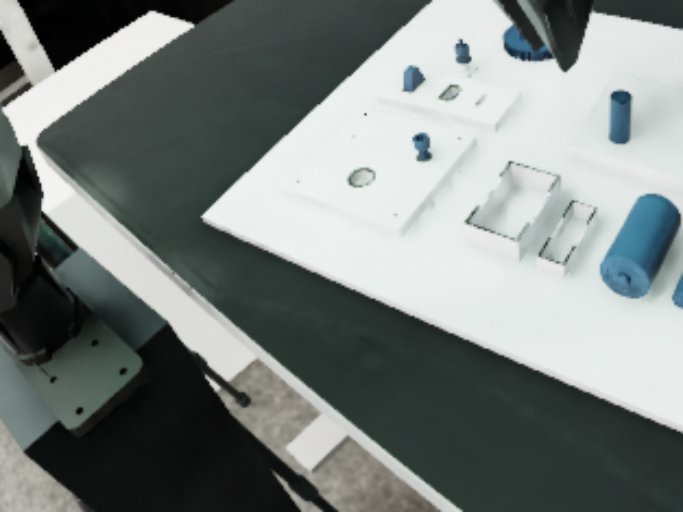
Q1. The large blue cylinder at (636,247) further away than the spot at (308,229)?
A1. no

Q2. Report the depth value at the spot at (339,129). Measure in cm. Reply in plain English.
A2. About 54.6 cm.

Q3. the camera and the spot at (662,476) more than 15 cm apart?
A3. yes

Q4. closest to cam between the spot at (90,271) and the spot at (511,325)? Reply in plain English.
A4. The spot at (511,325), it seems.

Q5. Please determine how far apart the spot at (308,229) and the spot at (90,271) are. Measure in cm. Reply in plain English.
A5. Around 18.7 cm.

Q6. I want to know how far the large blue cylinder at (636,247) is from the spot at (511,325). Measure in cm. Reply in plain English.
A6. About 8.6 cm, straight-line.

Q7. depth from camera for the spot at (535,415)
Measure in cm. Reply in plain English.
A7. 35.5 cm, roughly.

